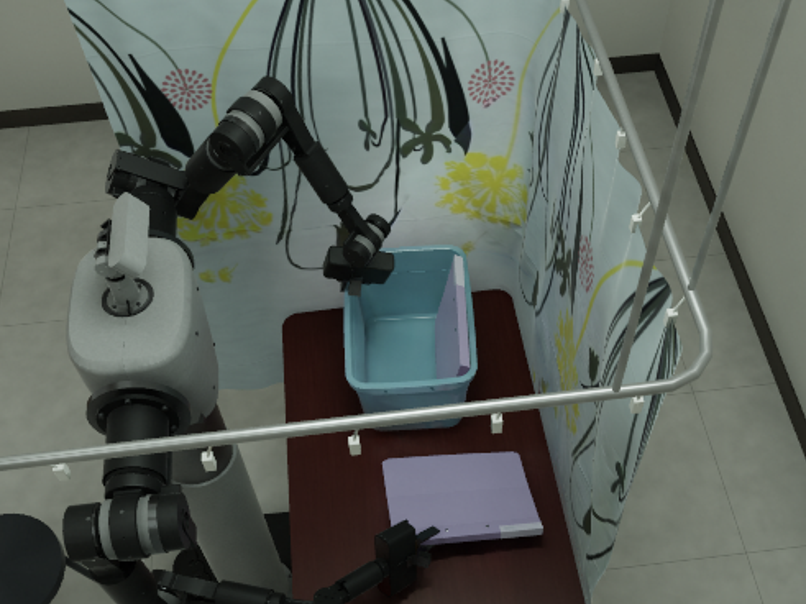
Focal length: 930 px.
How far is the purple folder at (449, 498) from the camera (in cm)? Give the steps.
Physical size ≈ 31.8 cm
Edge pixels: (387, 503), (530, 493)
Size in the image = √((530 − 387)² + (503 − 493)²) = 143 px
Distance = focal length × physical size / size in the image = 930 × 31.8 / 143 = 206.8 cm
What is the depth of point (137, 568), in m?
1.62
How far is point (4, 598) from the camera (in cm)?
228.9
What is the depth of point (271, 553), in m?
2.49
